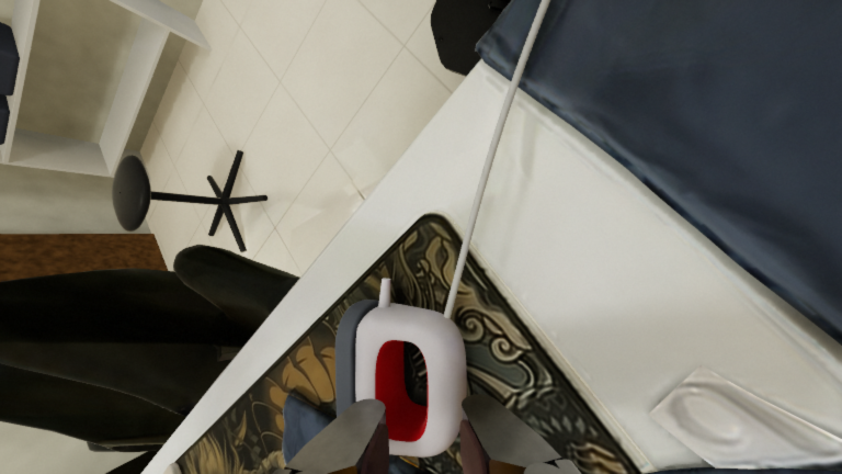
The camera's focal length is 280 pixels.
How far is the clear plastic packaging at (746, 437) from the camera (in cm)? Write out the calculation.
Real size ≈ 4.0 cm
Opposite edges: (731, 468), (766, 401)
Size in pixels = √((766 − 731)² + (468 − 401)²) = 76 px
Depth = focal length × real size / size in pixels = 280 × 4.0 / 76 = 14.7 cm
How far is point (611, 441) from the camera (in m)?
0.175
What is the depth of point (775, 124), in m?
0.136
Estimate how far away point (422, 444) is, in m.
0.186
